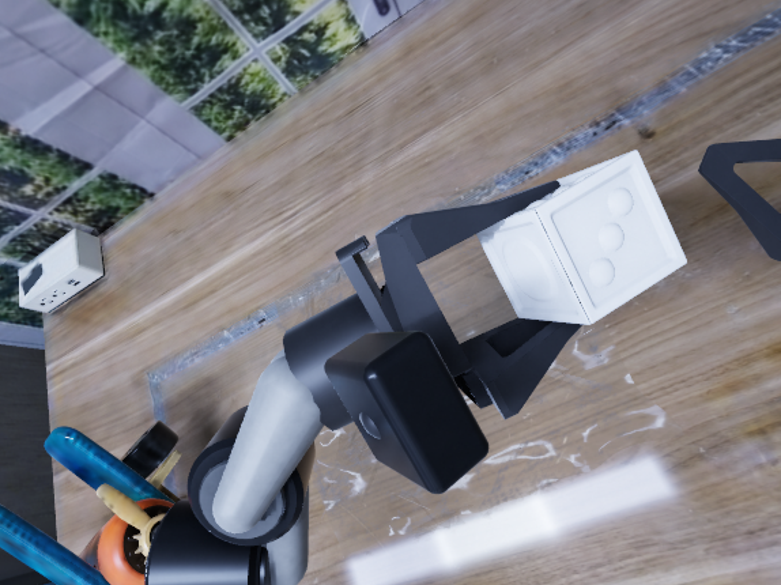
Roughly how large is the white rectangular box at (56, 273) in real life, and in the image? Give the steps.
True size: about 15.2 cm
Opposite edges: (19, 299), (100, 245)
Size in the image = sqrt((100 - 19)^2 + (299 - 245)^2) = 97 px
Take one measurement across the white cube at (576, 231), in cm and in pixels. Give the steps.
True size: about 5.4 cm
Opposite edges: (556, 190), (615, 308)
Size in the image = sqrt((615 - 556)^2 + (308 - 190)^2) = 132 px
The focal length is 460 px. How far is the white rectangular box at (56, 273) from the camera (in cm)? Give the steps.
Depth = focal length * true size / size in the image = 460 * 15.2 / 97 = 72.1 cm
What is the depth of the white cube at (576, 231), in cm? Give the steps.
Depth = focal length * true size / size in the image = 460 * 5.4 / 132 = 18.8 cm
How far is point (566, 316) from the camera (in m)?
0.196
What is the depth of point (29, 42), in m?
0.449
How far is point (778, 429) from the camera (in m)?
0.332
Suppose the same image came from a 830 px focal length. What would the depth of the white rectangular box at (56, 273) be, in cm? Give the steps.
Depth = focal length * true size / size in the image = 830 * 15.2 / 97 = 130.1 cm
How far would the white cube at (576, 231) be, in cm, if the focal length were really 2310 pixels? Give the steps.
Depth = focal length * true size / size in the image = 2310 * 5.4 / 132 = 94.5 cm
